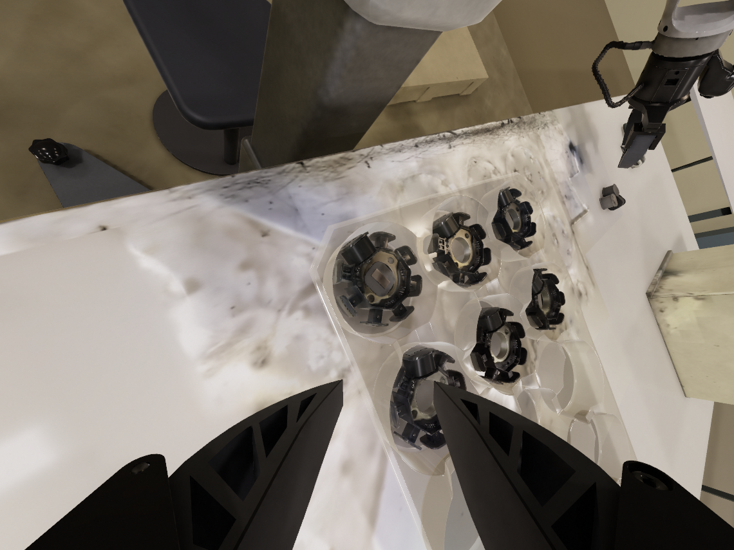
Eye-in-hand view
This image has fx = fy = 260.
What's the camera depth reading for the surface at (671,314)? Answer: 55.7 centimeters
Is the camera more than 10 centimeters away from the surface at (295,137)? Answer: Yes
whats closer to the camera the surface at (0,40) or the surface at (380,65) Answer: The surface at (380,65)
